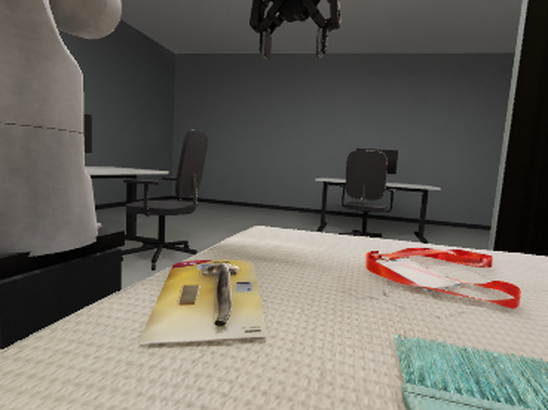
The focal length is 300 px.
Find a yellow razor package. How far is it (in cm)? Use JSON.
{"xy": [220, 294], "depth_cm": 26.1}
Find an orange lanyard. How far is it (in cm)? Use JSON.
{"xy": [423, 274], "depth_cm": 38.1}
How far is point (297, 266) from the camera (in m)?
0.40
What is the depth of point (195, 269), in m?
0.35
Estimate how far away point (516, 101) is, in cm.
96.0
